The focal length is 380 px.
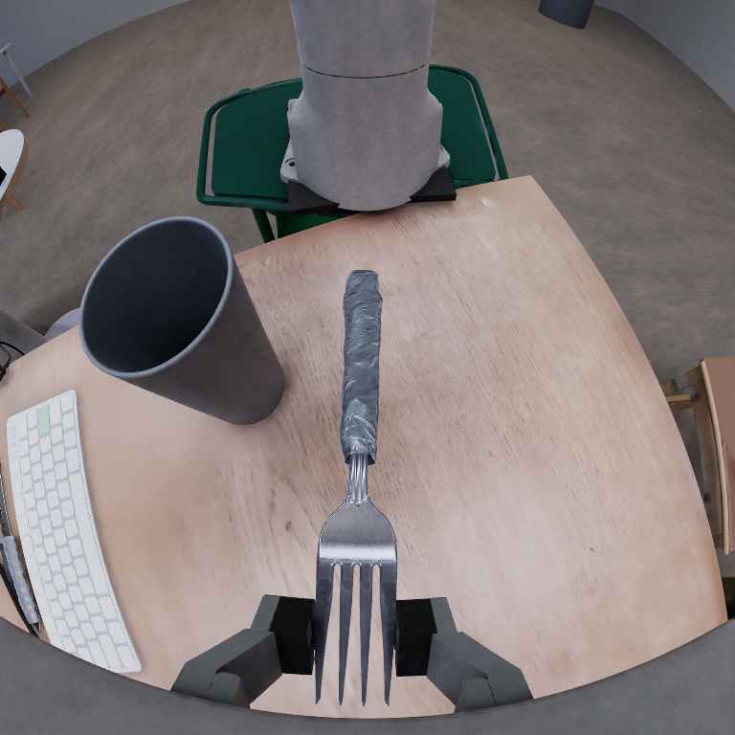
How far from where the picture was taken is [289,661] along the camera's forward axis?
0.251 ft

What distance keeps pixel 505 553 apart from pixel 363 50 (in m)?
0.39

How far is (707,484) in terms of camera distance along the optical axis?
1.813 ft

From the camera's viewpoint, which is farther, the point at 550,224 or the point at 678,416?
the point at 678,416

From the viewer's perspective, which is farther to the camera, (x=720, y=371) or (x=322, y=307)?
(x=720, y=371)

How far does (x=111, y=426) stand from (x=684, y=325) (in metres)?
1.75

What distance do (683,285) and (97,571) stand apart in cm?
194.6

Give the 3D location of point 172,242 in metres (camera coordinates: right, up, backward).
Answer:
(-0.106, 0.068, -0.180)

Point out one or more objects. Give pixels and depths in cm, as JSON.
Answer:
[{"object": "white keyboard", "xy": [51, 541], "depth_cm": 24.3}, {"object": "dark gray cup", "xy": [144, 292], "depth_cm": 19.5}, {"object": "fork", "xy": [374, 545], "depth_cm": 11.4}, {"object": "knife", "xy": [15, 555], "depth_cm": 23.3}]

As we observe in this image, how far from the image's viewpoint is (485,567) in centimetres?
25.3

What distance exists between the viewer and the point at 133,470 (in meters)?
0.28

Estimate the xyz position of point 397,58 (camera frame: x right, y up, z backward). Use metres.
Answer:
(0.022, 0.225, -0.211)

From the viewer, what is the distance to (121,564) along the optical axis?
250 mm

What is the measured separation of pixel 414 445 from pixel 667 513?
0.26 meters

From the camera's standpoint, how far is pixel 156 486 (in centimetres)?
27.4

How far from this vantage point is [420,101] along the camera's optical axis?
26.6 cm

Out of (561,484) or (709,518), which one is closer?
(561,484)

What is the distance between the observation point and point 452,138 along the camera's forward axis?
0.42 m
